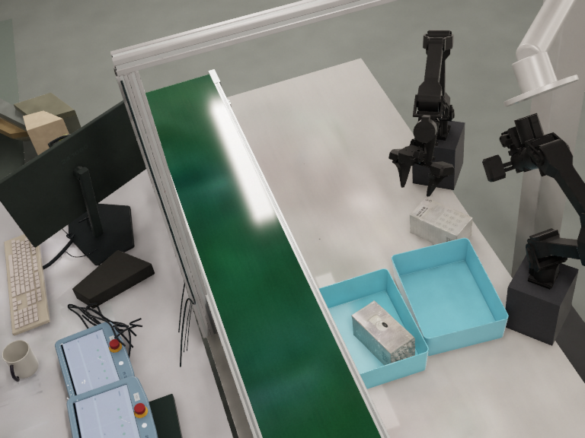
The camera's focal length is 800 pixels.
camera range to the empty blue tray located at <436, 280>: 2.37 meters
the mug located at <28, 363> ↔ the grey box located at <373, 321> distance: 1.04 meters
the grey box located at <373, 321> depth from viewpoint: 2.18 meters
